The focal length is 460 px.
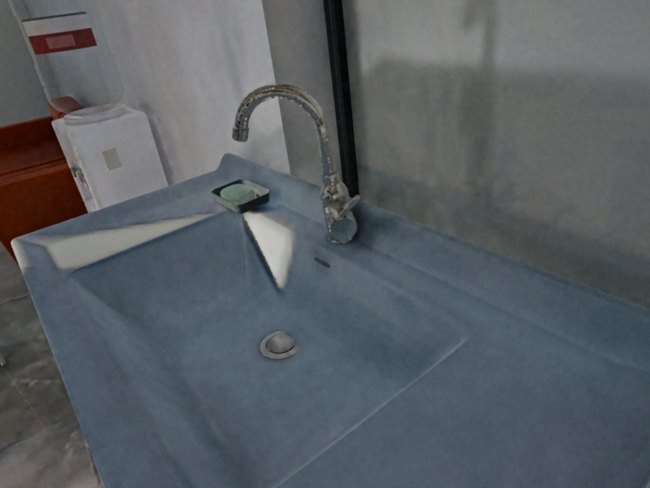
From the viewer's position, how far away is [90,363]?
22.63 inches

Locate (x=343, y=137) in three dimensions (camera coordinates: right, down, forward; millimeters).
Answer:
(41, -234, 1007)

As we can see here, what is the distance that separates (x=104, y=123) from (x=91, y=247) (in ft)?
3.06

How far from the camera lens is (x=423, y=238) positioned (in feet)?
2.23

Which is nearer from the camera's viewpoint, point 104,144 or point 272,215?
point 272,215

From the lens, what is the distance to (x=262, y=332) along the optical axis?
81.4 cm

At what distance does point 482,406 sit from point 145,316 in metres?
0.62

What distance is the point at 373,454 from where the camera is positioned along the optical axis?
0.42 meters

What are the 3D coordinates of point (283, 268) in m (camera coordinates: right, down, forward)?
(-0.077, 0.046, 0.857)

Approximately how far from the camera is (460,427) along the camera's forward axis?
435mm

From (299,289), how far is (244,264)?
0.591ft

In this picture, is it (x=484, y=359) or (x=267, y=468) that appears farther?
(x=267, y=468)

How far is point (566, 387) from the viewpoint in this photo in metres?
0.46

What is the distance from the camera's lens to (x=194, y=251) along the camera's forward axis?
91.2cm

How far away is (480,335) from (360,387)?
8.20 inches

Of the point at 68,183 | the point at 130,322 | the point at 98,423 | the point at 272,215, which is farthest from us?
the point at 68,183

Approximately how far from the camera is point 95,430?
1.545 feet
